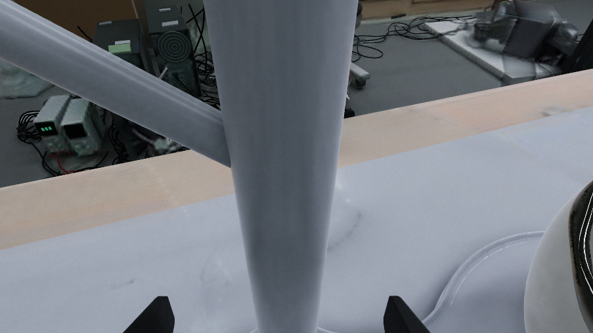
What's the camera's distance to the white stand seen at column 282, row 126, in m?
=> 0.044 m or so.
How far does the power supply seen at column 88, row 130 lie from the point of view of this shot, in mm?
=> It's about 1356 mm away.
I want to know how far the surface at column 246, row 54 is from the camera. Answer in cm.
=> 3.8 cm or so.
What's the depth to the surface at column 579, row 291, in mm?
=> Roughly 97 mm from the viewpoint.
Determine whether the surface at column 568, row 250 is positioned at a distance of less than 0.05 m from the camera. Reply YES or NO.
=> NO
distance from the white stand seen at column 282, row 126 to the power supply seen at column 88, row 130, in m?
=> Straight line: 1.581 m.
